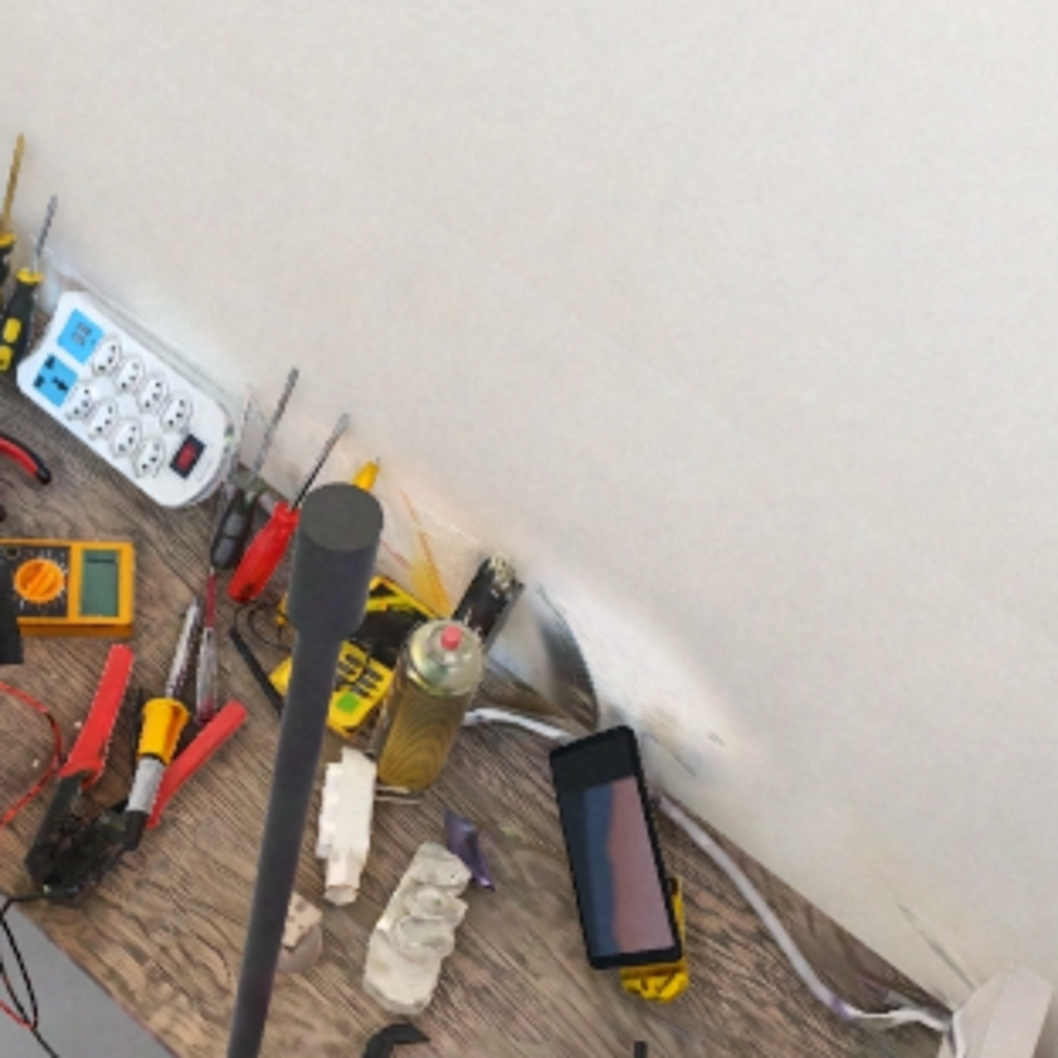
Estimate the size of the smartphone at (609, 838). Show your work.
Physical size ≈ 16.7 cm
Endpoints: (587, 736), (638, 966)
Size in pixels = √((638 - 587)² + (966 - 736)²) = 236 px
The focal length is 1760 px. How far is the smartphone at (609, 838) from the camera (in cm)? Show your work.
Depth = focal length · physical size / size in pixels = 1760 · 16.7 / 236 = 124.5 cm
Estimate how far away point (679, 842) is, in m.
1.276
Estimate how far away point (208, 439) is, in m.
1.353
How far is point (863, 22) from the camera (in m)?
0.784
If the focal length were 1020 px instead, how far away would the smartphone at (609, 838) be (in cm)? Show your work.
Depth = focal length · physical size / size in pixels = 1020 · 16.7 / 236 = 72.2 cm
